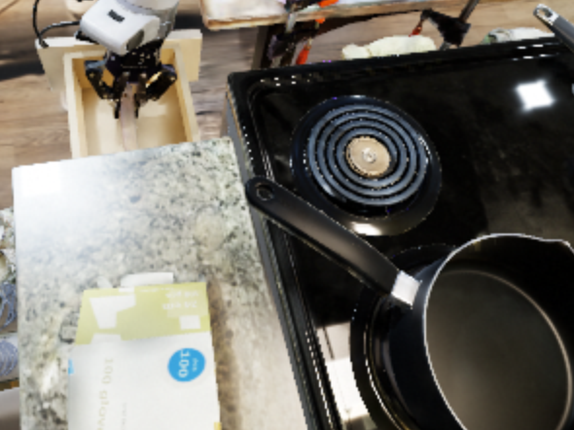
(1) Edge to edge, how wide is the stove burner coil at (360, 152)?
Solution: 5.6 in
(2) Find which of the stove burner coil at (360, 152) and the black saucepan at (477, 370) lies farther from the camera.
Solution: The stove burner coil
